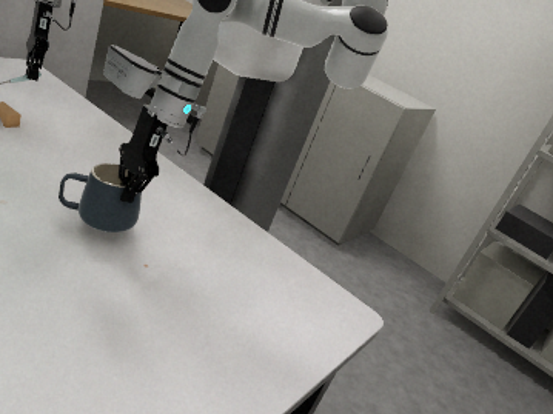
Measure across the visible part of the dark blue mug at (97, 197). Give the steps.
True size ≈ 12.8 cm
Edges: (58, 197), (141, 197)
Size in pixels = 141 - 58 = 83 px
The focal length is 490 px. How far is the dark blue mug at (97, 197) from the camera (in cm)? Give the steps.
Distance = focal length · true size / size in pixels = 490 · 12.8 / 83 = 75.6 cm
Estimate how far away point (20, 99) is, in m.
1.11
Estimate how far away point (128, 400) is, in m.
0.56
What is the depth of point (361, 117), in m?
2.51
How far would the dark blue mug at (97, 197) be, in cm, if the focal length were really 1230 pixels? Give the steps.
Distance = focal length · true size / size in pixels = 1230 · 12.8 / 83 = 189.7 cm
